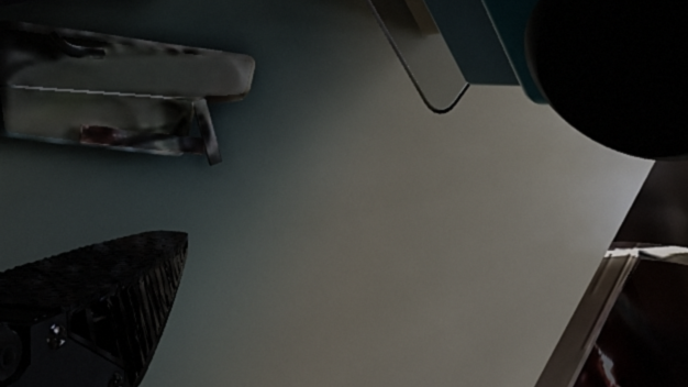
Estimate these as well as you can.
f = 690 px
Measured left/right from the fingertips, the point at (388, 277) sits 1.0 inches right.
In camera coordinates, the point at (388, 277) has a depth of 16.0 inches.
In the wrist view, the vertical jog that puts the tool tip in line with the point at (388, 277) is 3.6 inches down.
